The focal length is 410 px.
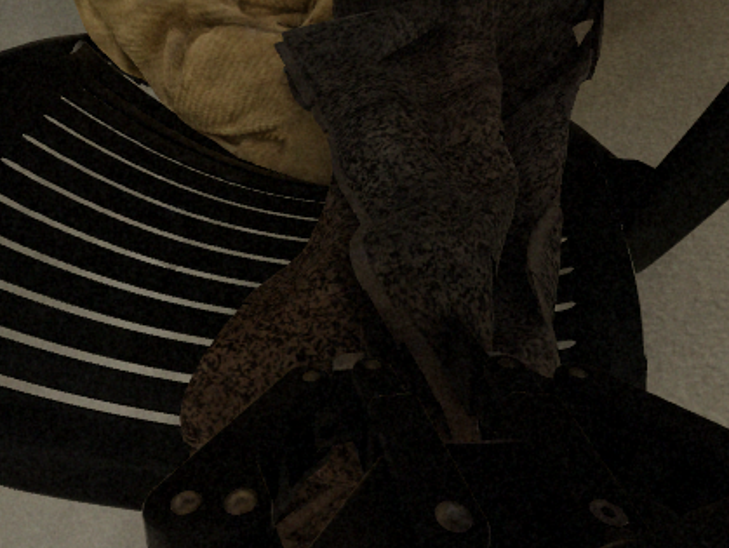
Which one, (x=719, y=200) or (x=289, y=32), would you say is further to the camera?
(x=719, y=200)

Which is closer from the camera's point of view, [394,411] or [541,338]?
[394,411]

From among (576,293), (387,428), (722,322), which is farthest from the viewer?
(722,322)

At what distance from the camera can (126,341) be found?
10.23 inches

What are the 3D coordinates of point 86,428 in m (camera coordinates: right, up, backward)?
(-0.167, -0.092, -0.233)

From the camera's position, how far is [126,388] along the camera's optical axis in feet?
0.819

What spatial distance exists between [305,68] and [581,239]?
22.0 cm

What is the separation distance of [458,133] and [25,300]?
276mm

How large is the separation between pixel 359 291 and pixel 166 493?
0.128 m

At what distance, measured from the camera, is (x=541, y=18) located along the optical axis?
0.914 ft

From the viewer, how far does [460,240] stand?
0.590 feet

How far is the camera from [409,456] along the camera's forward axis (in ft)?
0.264

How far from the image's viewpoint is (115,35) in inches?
14.07

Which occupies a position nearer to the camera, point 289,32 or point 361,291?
point 361,291

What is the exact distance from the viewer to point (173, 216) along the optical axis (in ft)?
1.026

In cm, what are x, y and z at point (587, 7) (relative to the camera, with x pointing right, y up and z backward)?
(15.9, 19.2, -30.3)

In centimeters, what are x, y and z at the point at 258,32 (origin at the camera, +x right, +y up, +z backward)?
(-8.5, 19.0, -31.3)

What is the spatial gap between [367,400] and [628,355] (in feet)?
0.691

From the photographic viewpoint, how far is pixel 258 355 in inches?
7.16

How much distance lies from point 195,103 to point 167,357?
206 millimetres

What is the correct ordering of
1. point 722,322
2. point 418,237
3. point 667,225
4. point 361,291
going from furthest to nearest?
point 722,322 > point 667,225 > point 361,291 > point 418,237

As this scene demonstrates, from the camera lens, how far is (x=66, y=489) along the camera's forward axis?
22.0 cm

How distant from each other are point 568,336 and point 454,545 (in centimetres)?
23.6
